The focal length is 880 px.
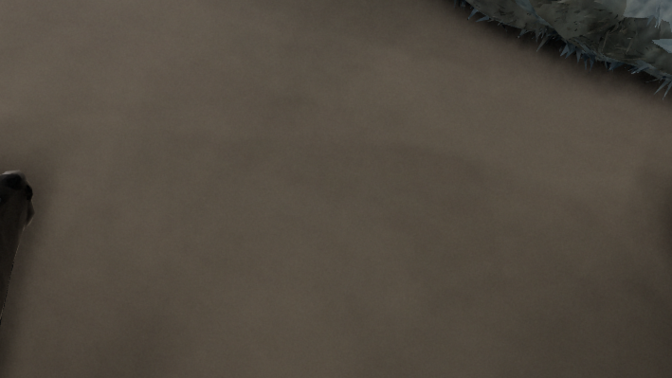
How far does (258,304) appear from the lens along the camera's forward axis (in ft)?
0.360

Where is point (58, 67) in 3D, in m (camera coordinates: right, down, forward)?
(-0.043, -0.019, 0.134)

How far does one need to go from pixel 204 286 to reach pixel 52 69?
0.047 m

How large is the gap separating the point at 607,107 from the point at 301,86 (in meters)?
0.045

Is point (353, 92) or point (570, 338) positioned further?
point (353, 92)

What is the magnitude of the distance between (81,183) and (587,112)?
0.073 meters

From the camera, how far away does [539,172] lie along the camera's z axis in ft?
0.401

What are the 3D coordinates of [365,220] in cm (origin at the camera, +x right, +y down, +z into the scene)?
(0.4, 0.4, 11.7)

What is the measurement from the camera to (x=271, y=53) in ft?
0.446

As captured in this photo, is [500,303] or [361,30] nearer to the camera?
[500,303]

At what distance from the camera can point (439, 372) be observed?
0.105m

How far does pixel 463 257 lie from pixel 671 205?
30 millimetres

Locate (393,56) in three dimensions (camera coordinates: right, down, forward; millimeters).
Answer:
(9, -21, 136)

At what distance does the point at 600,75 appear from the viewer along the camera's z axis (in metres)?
0.133

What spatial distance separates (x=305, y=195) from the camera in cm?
12.0

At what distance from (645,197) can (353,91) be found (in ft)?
0.143

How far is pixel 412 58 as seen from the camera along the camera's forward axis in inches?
5.33

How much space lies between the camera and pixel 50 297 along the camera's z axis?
11.0 centimetres

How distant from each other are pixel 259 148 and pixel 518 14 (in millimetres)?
43

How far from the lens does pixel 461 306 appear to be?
110 millimetres

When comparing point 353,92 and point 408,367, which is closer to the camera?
point 408,367
